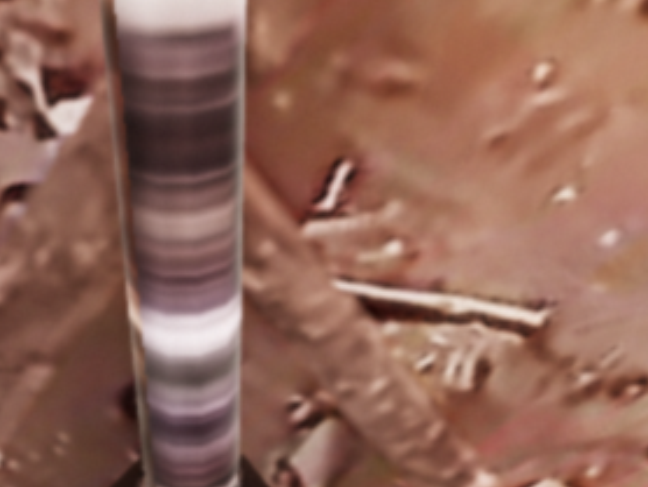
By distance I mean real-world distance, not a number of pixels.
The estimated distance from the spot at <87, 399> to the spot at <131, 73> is 137 mm.
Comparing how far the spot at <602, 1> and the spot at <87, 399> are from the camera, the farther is the spot at <87, 399>.
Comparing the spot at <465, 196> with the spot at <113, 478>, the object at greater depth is the spot at <113, 478>.
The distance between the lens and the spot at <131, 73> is 108 mm.
